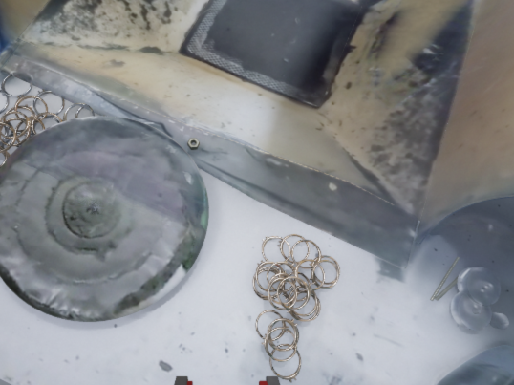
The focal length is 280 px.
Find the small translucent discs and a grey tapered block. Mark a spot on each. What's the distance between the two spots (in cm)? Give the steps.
Small translucent discs: at (479, 316), depth: about 18.0 cm
Grey tapered block: at (479, 378), depth: about 15.6 cm
Gap across the image: about 3.4 cm
Depth gap = 18.0 - 15.6 = 2.4 cm
Distance = sqrt(gap across the image^2 + depth gap^2) = sqrt(3.4^2 + 2.4^2) = 4.2 cm
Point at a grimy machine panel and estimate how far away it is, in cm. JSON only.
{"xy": [402, 137], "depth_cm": 22.6}
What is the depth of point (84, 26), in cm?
22.7
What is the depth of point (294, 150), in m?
0.211
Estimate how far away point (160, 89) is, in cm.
21.4
